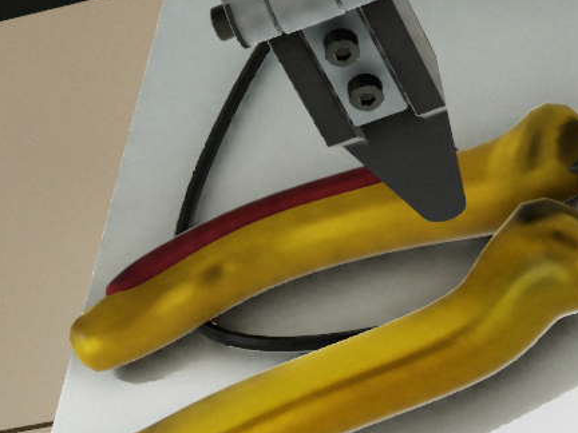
**Can you tell how far the surface at (125, 95) is from the camera?
(1) 2.02 m (2) 4.48 m (3) 3.01 m (4) 1.35 m**
1

**How distant is the yellow red pliers at pixel (557, 253) from the surface at (125, 95)?
(1) 1.56 m (2) 0.73 m**
1

**Please compute the straight-line distance between the surface at (91, 222) and the surface at (242, 182).
(1) 0.73 m (2) 1.39 m**
2

**Who's closer to the camera, the yellow red pliers at pixel (557, 253) or the surface at (67, 292)?
(1) the surface at (67, 292) (2) the yellow red pliers at pixel (557, 253)**
2

**How far is the surface at (375, 377) from me, looking through this camera?
(1) 1.98 m (2) 0.96 m (3) 0.47 m**
3

**Can you tell how far the surface at (111, 36) is from the camera?
(1) 2.08 m (2) 1.30 m**
1

**farther from camera: the surface at (91, 222) or the surface at (242, 182)?
(1) the surface at (242, 182) (2) the surface at (91, 222)**
2

